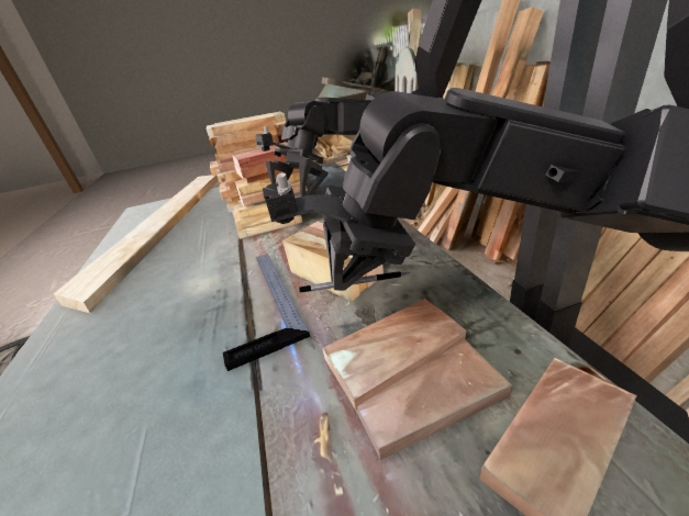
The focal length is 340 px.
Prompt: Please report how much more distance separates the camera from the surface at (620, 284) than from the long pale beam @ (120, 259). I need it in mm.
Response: Something like 510 millimetres.

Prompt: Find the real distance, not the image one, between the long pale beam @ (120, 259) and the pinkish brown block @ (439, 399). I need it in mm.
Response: Roughly 813 millimetres in a straight line.

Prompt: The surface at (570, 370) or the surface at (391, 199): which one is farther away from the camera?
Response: The surface at (570, 370) is farther.

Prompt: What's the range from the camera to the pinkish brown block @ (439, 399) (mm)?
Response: About 400 millimetres.

